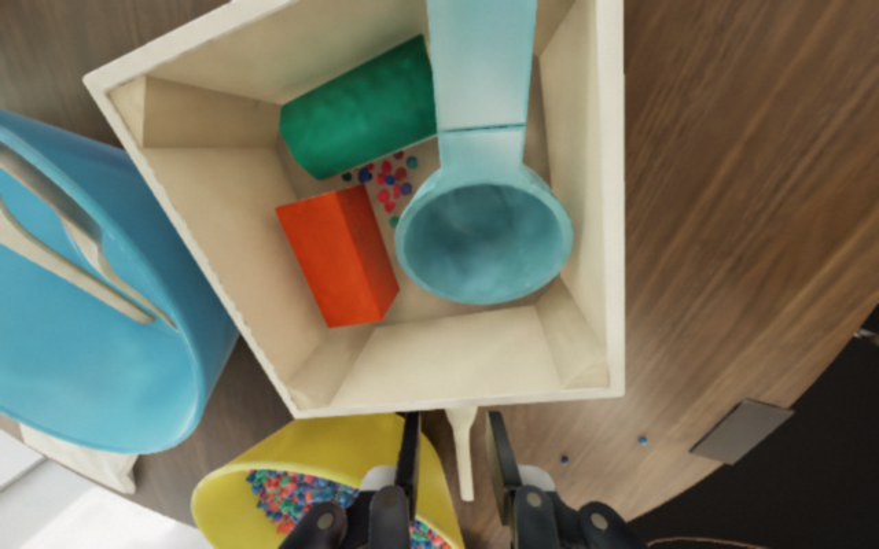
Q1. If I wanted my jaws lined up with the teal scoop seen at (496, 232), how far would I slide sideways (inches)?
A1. 0.8 inches to the right

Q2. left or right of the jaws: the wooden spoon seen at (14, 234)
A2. left

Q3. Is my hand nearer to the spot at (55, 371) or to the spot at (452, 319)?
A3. the spot at (452, 319)

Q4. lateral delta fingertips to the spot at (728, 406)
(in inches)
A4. 6.4 inches to the right

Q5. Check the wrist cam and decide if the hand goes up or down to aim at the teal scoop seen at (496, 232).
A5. up

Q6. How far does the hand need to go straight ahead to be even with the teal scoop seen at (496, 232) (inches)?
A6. 0.6 inches

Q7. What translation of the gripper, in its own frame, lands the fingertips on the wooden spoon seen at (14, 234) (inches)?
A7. 7.7 inches to the left / 3.7 inches up / 0.3 inches forward

